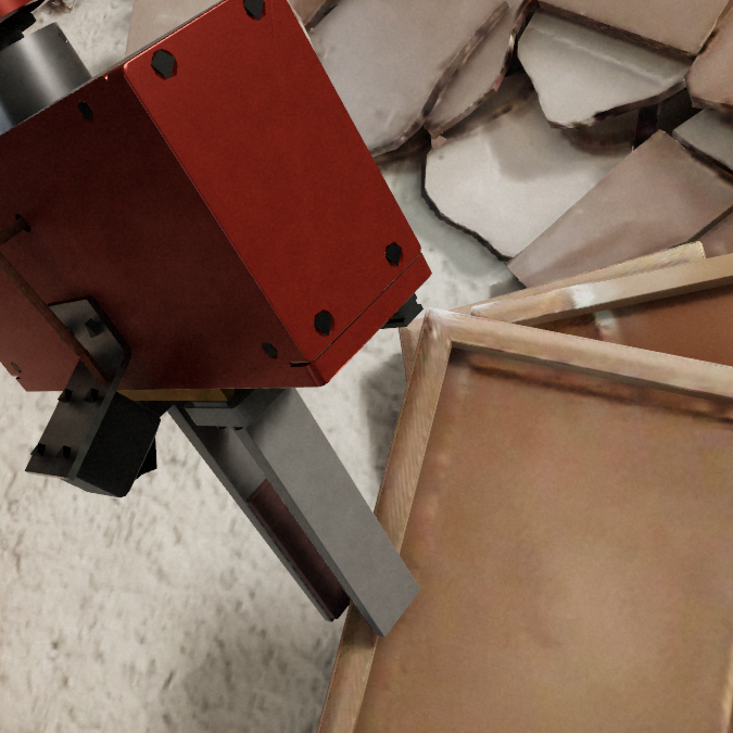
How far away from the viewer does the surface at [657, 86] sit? Along the camera's viewing axis, the surface at [657, 86] is 43.1 cm out.
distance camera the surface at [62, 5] The estimated depth of the surface at [62, 5] from the camera is 62.8 cm.
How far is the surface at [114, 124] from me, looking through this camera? In this image, the depth of the surface at [114, 124] is roughly 17.7 cm.
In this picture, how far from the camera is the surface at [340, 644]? The surface at [340, 644] has a depth from the camera of 29.6 cm.
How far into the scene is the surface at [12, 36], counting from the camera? The surface at [12, 36] has a depth from the camera of 22.5 cm.
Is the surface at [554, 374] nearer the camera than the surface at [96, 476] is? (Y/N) N
